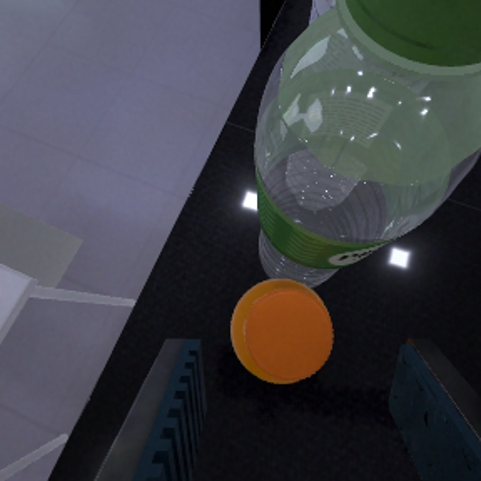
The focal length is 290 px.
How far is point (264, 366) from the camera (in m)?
0.09
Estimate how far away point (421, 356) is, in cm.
7.0
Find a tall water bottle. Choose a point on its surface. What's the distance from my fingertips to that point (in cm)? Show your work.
Where the fingertips would meet: at (296, 376), depth ≈ 7.9 cm
Tall water bottle: at (386, 141), depth ≈ 5.9 cm
Forward = object depth − fingertip depth = 5.9 − 7.9 = -2.0 cm
Right of the fingertips ≈ 1.5 cm
Down from the fingertips ≈ -5.6 cm
Distance = √(forward² + right² + down²) = √((-2.0)² + 1.5² + (-5.6)²) = 6.1 cm
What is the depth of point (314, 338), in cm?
9.2
